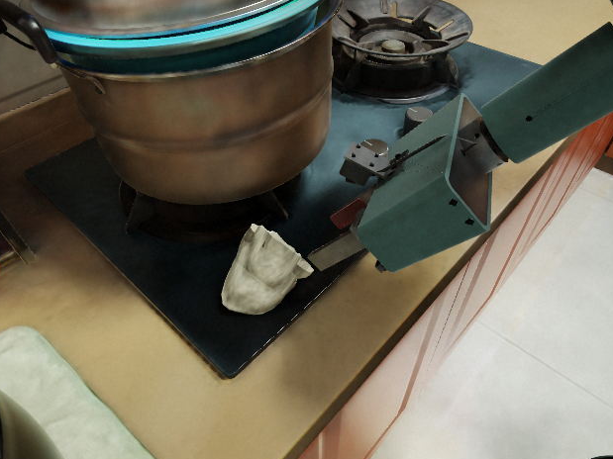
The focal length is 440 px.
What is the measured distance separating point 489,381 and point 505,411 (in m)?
0.082

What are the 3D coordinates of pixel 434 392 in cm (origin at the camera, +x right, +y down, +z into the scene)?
(34.1, 43.5, 118.7)

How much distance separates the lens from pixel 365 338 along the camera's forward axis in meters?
0.434

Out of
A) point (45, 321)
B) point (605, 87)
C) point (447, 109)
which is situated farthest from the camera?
point (45, 321)

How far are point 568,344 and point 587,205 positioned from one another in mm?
641

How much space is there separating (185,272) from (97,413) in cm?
15.7

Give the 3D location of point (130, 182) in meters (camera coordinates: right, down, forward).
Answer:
(-0.184, -0.049, 0.464)

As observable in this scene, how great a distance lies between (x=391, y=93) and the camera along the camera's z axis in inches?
28.57

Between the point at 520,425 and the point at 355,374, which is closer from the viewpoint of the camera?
the point at 355,374

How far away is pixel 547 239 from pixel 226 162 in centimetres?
145.4

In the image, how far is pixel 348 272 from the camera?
490 mm

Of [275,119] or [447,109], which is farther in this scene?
[275,119]

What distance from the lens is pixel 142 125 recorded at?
381 mm

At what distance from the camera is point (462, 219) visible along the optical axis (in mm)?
264

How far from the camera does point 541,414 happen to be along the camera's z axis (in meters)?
1.140

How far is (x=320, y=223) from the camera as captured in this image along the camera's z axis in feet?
1.742

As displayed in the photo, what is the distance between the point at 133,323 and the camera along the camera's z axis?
0.452 m

